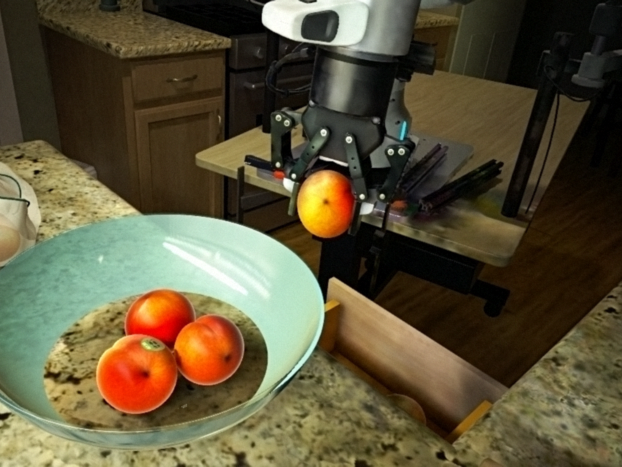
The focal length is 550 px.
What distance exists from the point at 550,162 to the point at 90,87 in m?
1.56

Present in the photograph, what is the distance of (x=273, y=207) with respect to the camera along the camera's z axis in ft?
8.21

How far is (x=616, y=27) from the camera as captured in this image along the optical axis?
2.073 feet

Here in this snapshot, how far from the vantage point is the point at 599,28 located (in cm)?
63.7

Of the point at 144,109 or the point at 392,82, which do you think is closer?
the point at 392,82

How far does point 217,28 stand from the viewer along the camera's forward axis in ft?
6.79

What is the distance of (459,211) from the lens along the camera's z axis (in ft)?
3.38

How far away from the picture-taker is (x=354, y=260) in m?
1.19

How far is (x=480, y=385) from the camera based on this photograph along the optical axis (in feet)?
2.17

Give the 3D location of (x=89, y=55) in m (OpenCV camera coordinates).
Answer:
(-0.777, -0.625, 1.902)

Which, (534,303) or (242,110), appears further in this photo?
(534,303)

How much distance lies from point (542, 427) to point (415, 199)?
566mm

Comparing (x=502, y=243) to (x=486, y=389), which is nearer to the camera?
(x=486, y=389)

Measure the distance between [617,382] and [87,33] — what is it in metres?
1.86

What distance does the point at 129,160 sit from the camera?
75.82 inches

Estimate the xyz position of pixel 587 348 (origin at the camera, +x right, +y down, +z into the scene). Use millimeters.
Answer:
(311, 130, 627)

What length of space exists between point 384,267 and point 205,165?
644 mm
